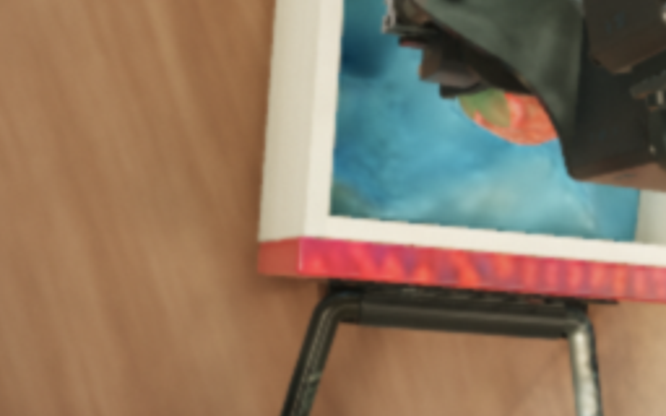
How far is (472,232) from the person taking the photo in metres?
0.397

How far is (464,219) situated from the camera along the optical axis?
16.81 inches

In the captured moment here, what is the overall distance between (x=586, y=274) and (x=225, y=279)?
122 mm

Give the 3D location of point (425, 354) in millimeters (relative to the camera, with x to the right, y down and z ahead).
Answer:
(30, 47, 481)

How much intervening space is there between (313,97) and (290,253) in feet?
0.139

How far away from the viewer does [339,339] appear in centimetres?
47.6

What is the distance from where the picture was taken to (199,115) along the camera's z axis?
0.471 m

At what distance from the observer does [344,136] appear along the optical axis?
0.435 metres

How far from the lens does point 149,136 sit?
1.537 feet

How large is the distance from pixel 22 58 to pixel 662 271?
0.201 m

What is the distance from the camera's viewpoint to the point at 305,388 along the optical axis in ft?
1.415

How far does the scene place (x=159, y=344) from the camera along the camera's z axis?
46.6cm

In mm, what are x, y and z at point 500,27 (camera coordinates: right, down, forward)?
(34, -37, 303)

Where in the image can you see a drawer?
[534, 300]
